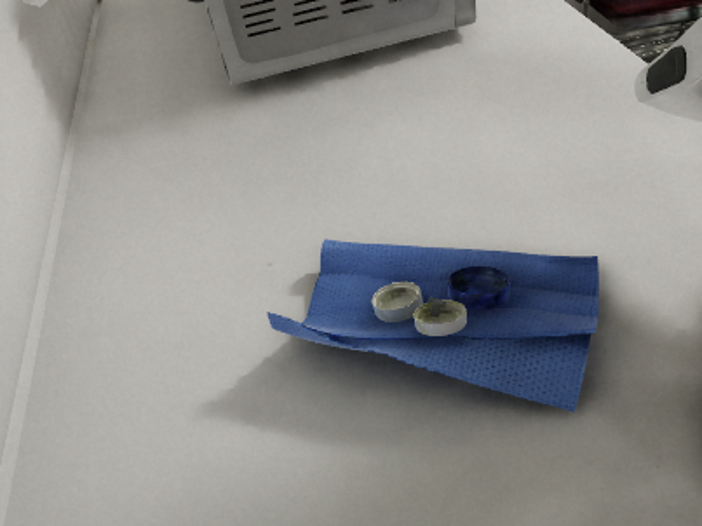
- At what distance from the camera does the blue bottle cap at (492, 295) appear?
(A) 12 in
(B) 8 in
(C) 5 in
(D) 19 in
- D
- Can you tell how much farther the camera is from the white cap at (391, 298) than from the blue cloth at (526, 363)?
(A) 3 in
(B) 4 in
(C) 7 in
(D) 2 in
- A
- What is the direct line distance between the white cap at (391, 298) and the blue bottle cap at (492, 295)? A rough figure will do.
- 3 in
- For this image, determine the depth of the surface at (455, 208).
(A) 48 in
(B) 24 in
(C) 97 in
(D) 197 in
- B
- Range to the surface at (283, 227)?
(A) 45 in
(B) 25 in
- B
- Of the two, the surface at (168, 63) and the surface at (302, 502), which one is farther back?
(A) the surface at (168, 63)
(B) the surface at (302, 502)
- A
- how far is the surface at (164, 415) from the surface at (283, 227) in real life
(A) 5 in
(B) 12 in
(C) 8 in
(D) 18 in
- C
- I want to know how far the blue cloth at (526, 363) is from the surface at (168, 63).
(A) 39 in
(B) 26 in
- B
